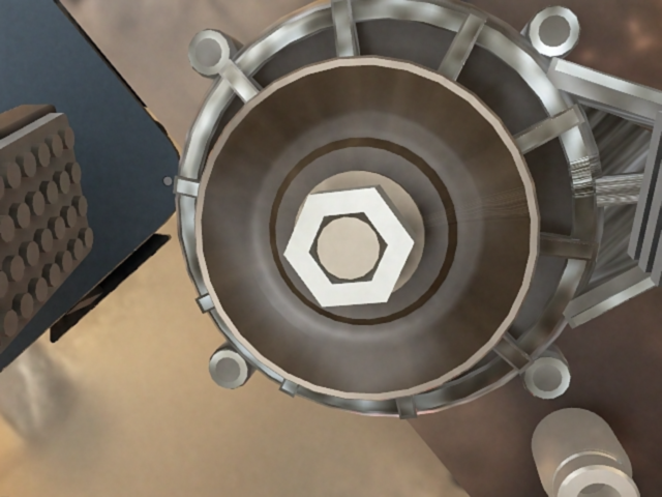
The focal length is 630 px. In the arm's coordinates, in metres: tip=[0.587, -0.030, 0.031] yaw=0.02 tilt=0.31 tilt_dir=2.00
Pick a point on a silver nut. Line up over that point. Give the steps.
Silver nut: pixel (314, 217)
Where the gripper would land: (375, 155)
Offset right in the picture ≈ -0.009 m
Offset up in the picture ≈ -0.012 m
Picture right, in the arm's axes = (cos(yaw), sin(yaw)) = (cos(0.02), sin(0.02)) = (1.000, 0.020)
Picture up, in the arm's axes = (-sin(yaw), cos(yaw)) = (-0.020, 1.000)
Move = offset right * picture right + offset up * picture up = -0.009 * (1.000, 0.020) + (-0.012) * (-0.020, 1.000) = (-0.009, -0.012) m
Target = tip + move = (0.587, -0.030) + (-0.009, -0.012) = (0.578, -0.042) m
Length of the move = sqrt((-0.009)^2 + (-0.012)^2) = 0.015 m
Already lined up (within 0.02 m)? 0.015 < 0.02, so yes
